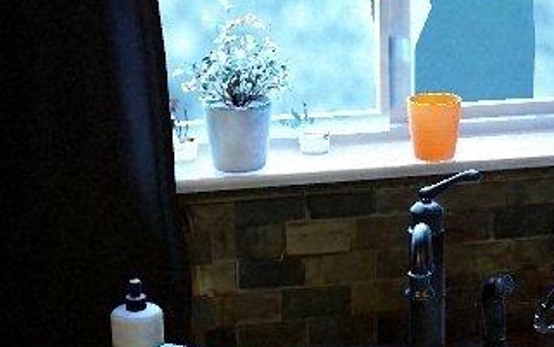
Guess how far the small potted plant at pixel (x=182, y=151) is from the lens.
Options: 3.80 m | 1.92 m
1.92 m

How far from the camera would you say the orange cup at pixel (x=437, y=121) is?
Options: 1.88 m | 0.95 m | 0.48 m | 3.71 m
1.88 m

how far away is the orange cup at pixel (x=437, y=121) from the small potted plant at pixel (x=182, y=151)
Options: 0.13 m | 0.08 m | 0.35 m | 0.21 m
0.35 m

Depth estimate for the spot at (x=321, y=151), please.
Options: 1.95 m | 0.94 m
1.95 m

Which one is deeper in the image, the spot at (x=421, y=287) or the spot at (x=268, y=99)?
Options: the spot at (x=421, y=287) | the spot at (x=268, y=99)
the spot at (x=268, y=99)

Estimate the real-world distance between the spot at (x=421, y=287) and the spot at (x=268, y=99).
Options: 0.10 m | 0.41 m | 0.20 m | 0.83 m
0.41 m

